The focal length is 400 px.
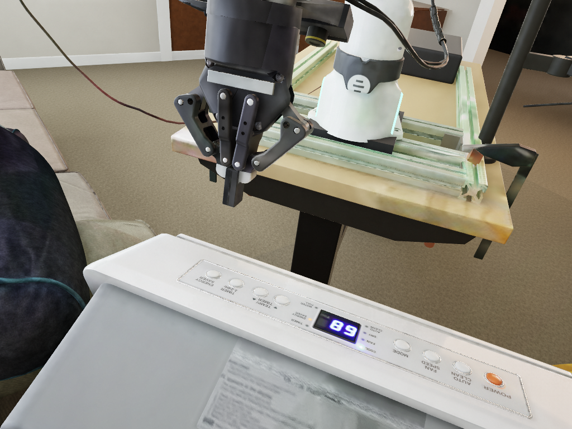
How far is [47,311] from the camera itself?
37.3 cm

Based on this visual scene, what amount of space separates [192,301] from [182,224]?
1.492 m

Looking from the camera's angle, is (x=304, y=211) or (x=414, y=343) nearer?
(x=414, y=343)

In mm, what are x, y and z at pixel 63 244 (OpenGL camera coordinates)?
(-243, -33, -431)

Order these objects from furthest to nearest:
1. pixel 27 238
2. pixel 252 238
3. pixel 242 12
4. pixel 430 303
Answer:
1. pixel 252 238
2. pixel 430 303
3. pixel 27 238
4. pixel 242 12

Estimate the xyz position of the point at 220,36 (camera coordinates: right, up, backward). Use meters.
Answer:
(-0.049, 0.133, -0.294)

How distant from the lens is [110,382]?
12.53 inches

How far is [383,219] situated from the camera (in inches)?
28.25

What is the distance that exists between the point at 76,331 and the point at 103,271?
0.056 meters

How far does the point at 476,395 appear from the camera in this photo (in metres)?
0.308

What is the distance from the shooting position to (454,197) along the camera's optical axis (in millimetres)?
693

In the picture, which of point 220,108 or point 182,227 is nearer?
point 220,108

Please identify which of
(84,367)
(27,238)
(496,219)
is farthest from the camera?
(496,219)

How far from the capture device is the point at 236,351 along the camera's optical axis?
1.086ft

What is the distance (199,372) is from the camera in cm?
32.2

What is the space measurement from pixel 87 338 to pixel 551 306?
1.797 metres

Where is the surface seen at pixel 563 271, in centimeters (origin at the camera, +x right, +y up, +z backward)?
(126.8, -25.9, -180.6)

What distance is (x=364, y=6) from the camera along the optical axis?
1.216 feet

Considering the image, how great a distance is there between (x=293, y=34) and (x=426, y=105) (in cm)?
87.2

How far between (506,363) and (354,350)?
142mm

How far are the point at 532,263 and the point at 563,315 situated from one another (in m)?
0.316

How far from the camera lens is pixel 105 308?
0.357 meters

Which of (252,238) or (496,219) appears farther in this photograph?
(252,238)
